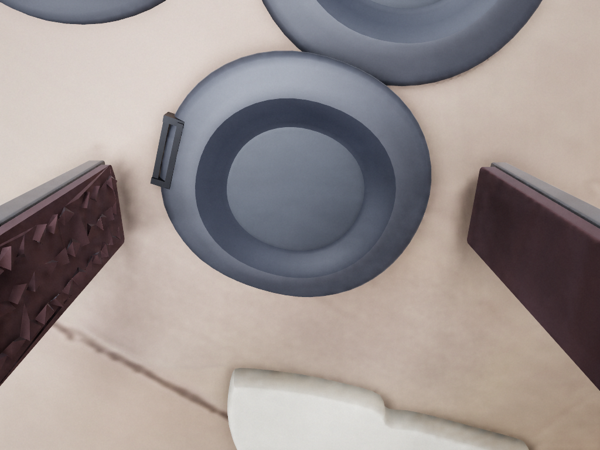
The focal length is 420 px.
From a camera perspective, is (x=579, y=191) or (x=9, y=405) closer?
(x=579, y=191)

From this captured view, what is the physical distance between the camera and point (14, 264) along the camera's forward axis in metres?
0.061

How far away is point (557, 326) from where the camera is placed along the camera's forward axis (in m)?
0.067

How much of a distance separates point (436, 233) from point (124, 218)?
3.26 inches

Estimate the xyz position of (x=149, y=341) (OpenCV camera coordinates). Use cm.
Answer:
(-4.5, 3.5, 12.4)

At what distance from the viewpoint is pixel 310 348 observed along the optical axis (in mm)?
125

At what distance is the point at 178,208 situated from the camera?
0.105m

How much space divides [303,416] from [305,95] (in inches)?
3.70

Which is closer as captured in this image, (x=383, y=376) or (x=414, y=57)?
(x=414, y=57)

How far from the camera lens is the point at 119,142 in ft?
0.329

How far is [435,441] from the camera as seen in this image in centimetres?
13.2

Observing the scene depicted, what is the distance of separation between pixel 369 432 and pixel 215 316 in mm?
61

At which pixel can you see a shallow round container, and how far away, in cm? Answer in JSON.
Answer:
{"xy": [276, 189], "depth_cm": 10.3}

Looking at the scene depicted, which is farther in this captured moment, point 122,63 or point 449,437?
point 449,437

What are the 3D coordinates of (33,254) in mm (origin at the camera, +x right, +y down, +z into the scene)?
(-42, 5, 65)

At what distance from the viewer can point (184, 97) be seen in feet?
0.319

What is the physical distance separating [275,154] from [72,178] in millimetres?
43

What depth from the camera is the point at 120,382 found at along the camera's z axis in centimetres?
13.0
